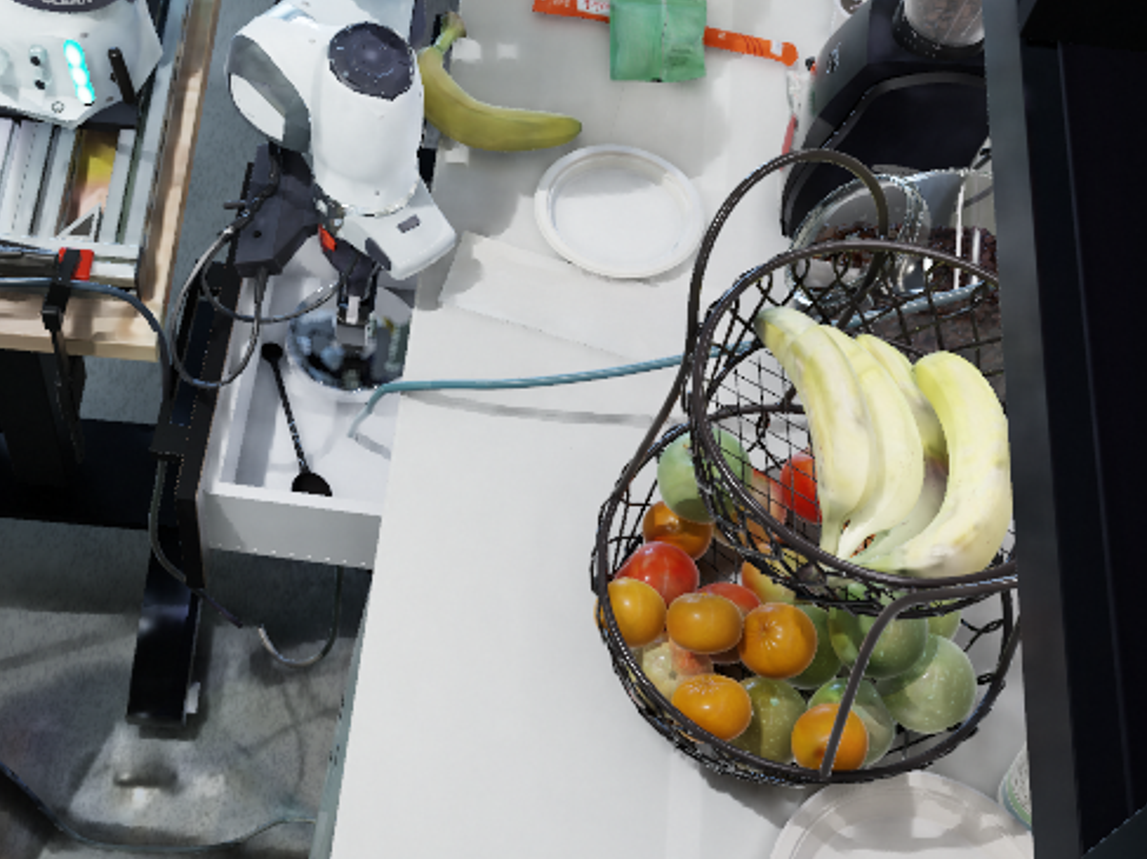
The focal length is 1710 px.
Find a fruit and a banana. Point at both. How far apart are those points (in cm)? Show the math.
Fruit: pixel (710, 613), depth ≈ 120.6 cm
Banana: pixel (467, 121), depth ≈ 154.2 cm
Offset in the image plane ≈ 45.2 cm
Depth offset = 154.2 - 120.6 = 33.6 cm
Straight-line distance = sqrt(offset in the image plane^2 + depth offset^2) = sqrt(45.2^2 + 33.6^2) = 56.3 cm
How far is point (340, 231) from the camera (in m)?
1.438
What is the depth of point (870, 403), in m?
1.062
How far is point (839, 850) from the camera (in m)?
1.247
